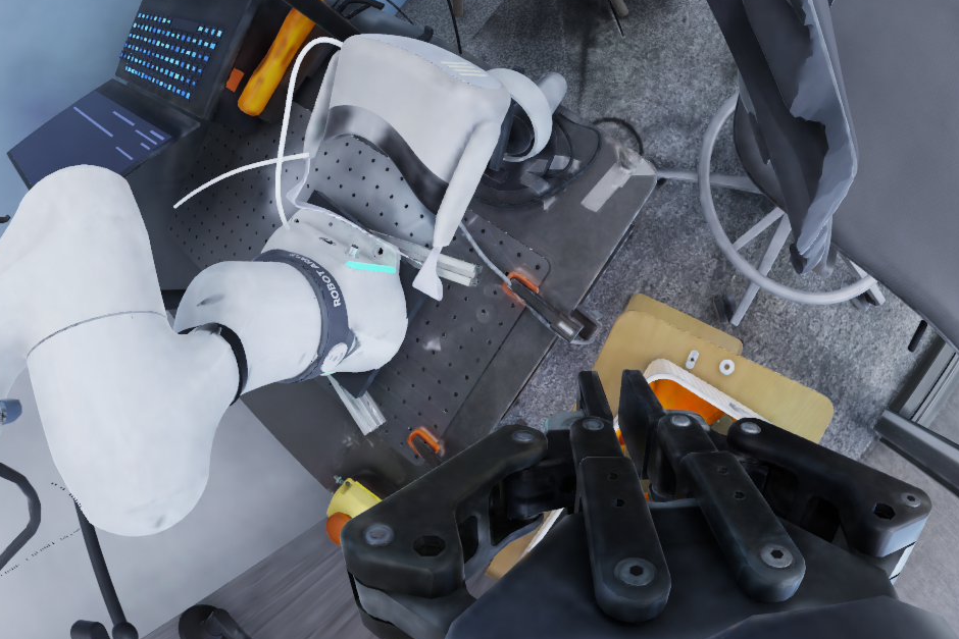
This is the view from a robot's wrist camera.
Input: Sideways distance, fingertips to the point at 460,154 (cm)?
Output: 7.7 cm left, roughly.
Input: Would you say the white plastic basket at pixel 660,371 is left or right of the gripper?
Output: For the white plastic basket at pixel 660,371, it's right.
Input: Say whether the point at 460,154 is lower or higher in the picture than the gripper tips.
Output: In the picture, the point at 460,154 appears higher than the gripper tips.
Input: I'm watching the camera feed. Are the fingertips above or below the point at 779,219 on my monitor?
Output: In the 2D image, the fingertips are below the point at 779,219.
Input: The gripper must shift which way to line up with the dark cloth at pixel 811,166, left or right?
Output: I'm going with right.
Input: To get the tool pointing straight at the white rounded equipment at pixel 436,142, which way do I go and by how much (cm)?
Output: It needs 9.5 cm left and 10.1 cm up.
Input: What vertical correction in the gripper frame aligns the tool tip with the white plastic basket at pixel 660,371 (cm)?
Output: The up/down offset of the white plastic basket at pixel 660,371 from the tool axis, in the end effector's frame, is 10.9 cm down.
